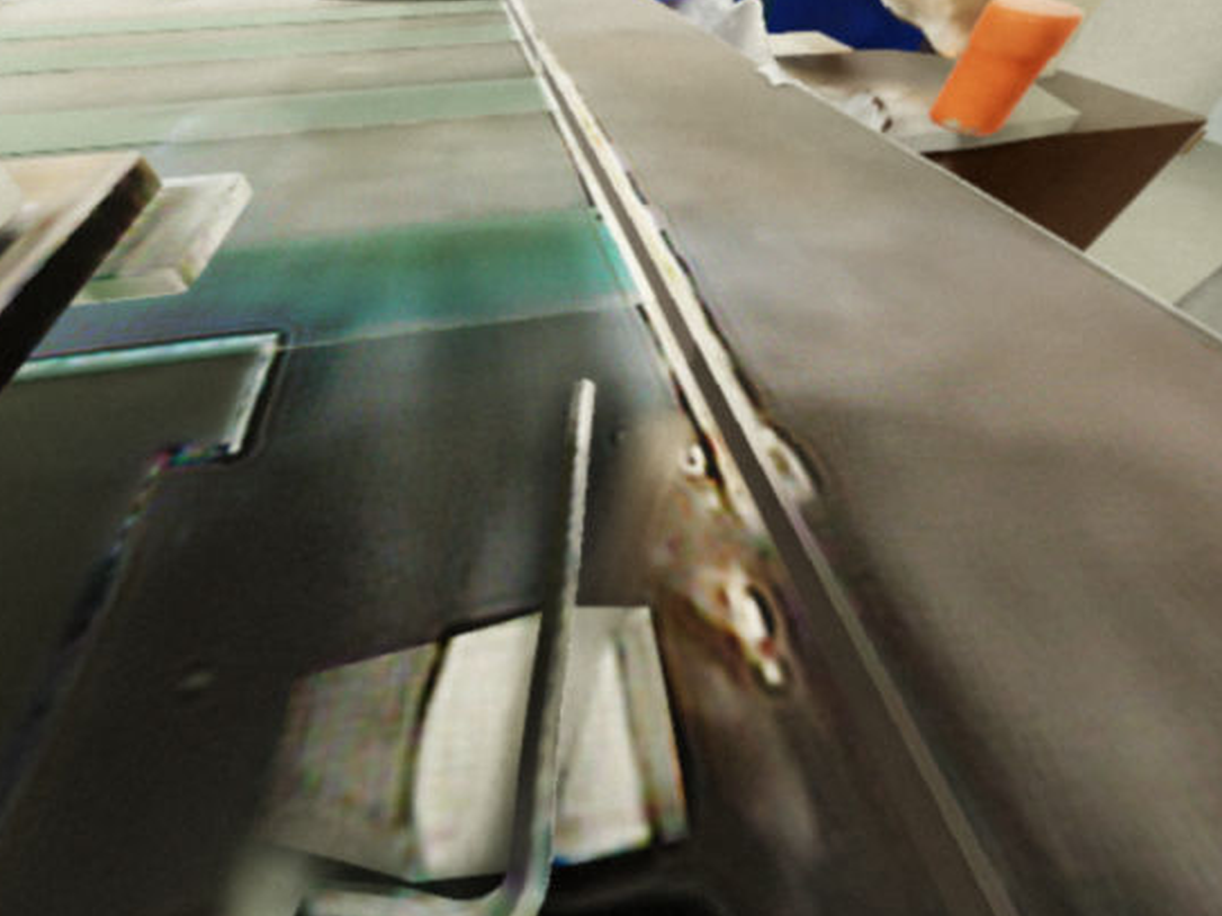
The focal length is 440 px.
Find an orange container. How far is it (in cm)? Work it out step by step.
Location: (1011, 48)
Edge pixels: (967, 36), (1032, 85)
Apparent size = sqrt((1032 - 967)^2 + (85 - 36)^2) = 81 px
Real size: about 6.0 cm
Distance from the camera = focal length * real size / apparent size = 440 * 6.0 / 81 = 32.6 cm
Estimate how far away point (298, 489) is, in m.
0.085
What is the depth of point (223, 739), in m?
0.060
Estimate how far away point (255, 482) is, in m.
0.086
